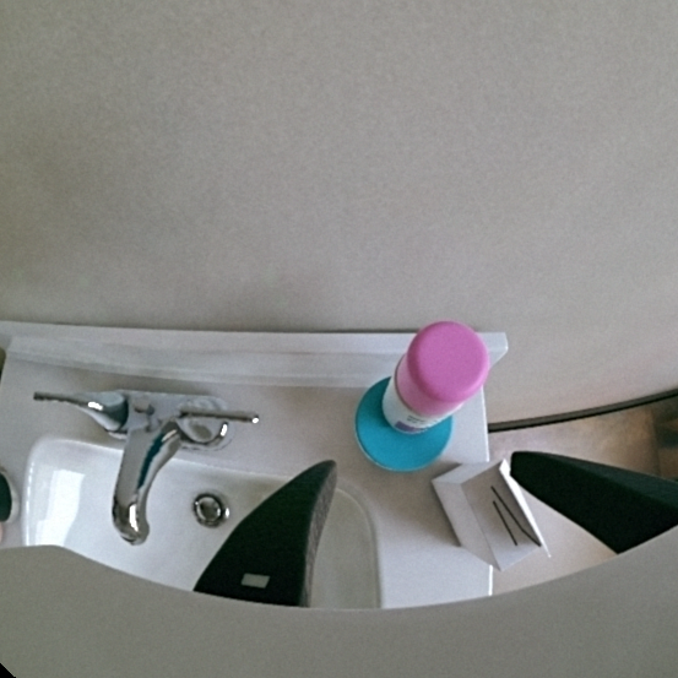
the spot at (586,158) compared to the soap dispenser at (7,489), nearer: the spot at (586,158)
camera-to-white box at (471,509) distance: 19.9 cm
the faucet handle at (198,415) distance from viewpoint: 24.0 cm
